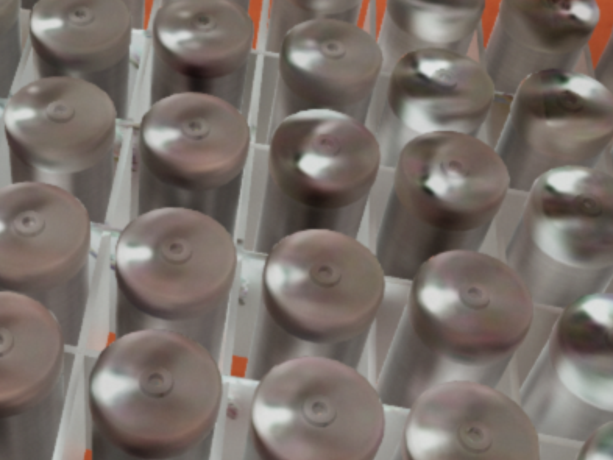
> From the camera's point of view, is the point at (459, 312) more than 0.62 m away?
no
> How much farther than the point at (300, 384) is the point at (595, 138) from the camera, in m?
0.074 m
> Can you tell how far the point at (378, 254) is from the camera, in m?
0.361 m
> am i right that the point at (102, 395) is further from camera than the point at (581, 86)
no
